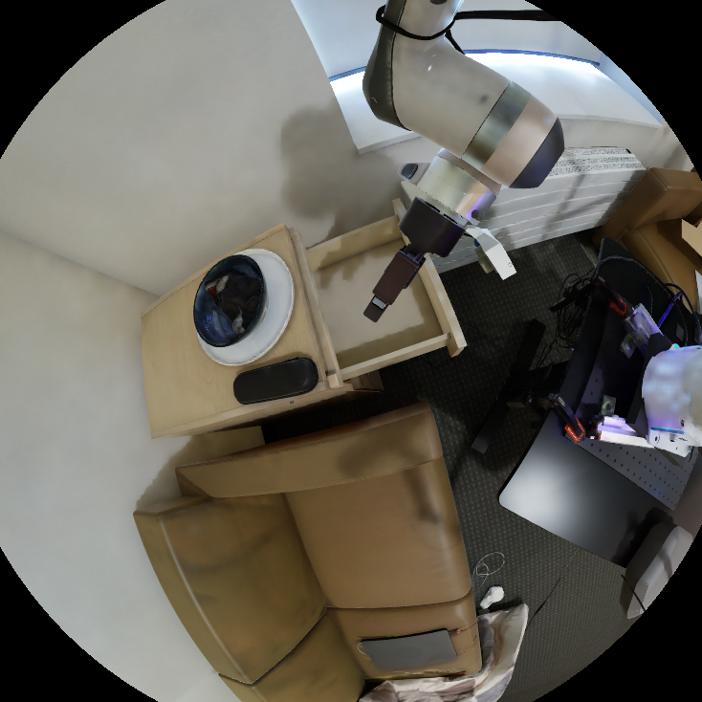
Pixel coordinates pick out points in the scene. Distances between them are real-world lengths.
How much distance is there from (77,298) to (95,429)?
35.6 centimetres

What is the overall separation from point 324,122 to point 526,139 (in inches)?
18.74

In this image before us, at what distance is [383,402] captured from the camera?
1.180 m

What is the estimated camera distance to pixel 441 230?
0.905ft

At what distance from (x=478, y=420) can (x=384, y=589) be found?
76.7 centimetres

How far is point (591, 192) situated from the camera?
0.590m

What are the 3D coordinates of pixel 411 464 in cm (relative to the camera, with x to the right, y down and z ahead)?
(11.0, 20.3, 45.4)

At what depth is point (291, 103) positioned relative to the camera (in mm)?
361

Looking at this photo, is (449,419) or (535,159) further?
(449,419)

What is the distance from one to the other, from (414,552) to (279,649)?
510 millimetres

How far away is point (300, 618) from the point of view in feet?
1.760

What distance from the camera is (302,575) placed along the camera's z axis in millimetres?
640

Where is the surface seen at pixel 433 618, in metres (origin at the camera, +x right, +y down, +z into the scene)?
(0.277, 0.869, 0.553)

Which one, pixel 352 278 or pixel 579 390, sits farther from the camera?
pixel 352 278

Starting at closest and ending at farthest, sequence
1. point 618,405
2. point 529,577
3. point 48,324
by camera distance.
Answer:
point 618,405 → point 48,324 → point 529,577

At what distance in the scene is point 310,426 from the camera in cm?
124.9

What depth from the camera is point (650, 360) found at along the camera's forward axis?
0.832 feet
